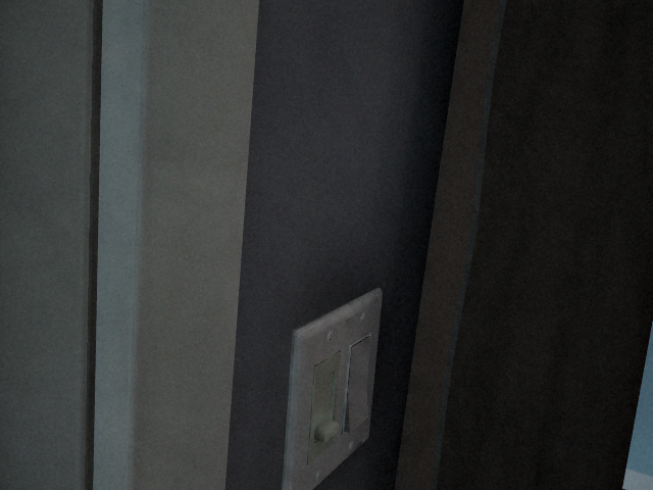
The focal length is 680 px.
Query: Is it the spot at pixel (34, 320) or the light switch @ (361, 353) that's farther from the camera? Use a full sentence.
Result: For the spot at pixel (34, 320) versus the light switch @ (361, 353), the deeper object is the light switch @ (361, 353).
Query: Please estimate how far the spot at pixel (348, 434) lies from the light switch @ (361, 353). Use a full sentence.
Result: The straight-line distance between the spot at pixel (348, 434) and the light switch @ (361, 353) is 5.9 centimeters.
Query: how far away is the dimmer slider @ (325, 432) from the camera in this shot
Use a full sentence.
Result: The distance from the camera to the dimmer slider @ (325, 432) comes out to 43.0 centimeters.
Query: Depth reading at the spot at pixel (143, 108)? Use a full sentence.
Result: From the lens, the spot at pixel (143, 108) is about 22.4 centimeters away.
